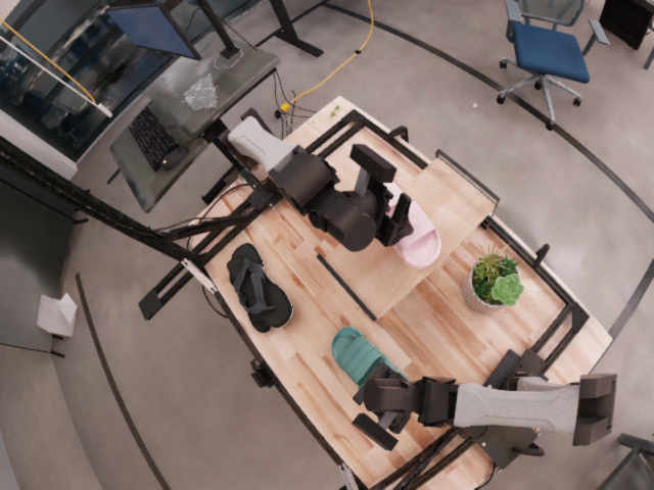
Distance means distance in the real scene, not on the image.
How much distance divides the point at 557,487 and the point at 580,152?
78.03 inches

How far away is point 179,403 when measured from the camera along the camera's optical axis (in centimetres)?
175.4

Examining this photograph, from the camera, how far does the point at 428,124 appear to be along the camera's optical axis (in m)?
1.953

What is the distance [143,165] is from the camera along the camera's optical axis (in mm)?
1201

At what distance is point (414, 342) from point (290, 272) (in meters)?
0.404

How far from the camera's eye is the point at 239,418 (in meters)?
1.640

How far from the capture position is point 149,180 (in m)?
1.157

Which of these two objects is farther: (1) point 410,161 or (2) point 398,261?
(1) point 410,161

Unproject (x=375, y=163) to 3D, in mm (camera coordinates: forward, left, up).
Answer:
(485, -74, 123)

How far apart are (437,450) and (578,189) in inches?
69.01

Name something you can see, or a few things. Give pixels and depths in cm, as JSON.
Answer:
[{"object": "mouse", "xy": [181, 151], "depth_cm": 111.8}, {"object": "green plant", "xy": [500, 288], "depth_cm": 65.9}, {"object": "keyboard", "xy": [155, 150], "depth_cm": 116.8}]

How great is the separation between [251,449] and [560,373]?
1.590 metres

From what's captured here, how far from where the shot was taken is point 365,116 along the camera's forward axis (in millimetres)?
1049

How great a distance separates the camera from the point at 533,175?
1661 millimetres

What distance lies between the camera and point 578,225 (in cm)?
149.4

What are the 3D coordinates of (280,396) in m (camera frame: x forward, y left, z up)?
(1.631, 0.251, -0.818)

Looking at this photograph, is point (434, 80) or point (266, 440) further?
point (434, 80)
